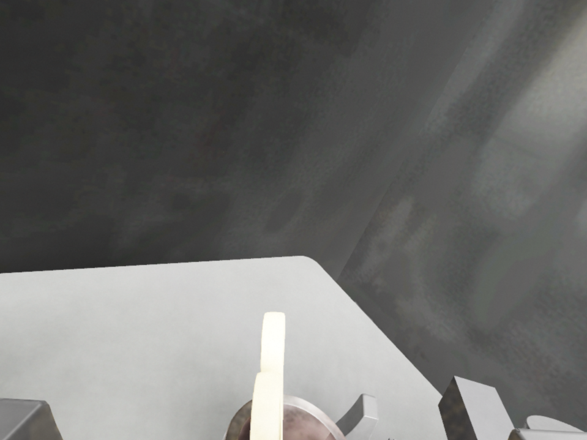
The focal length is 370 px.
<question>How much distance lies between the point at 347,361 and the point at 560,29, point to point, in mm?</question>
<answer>around 997 mm</answer>
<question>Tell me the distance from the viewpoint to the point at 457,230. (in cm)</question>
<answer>around 109.0 cm</answer>
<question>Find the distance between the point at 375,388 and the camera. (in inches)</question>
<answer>around 16.8 in</answer>
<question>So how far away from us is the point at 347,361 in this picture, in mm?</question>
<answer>around 448 mm</answer>
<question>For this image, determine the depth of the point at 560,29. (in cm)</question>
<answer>around 90.7 cm</answer>
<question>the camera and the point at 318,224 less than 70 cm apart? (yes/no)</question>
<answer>no</answer>
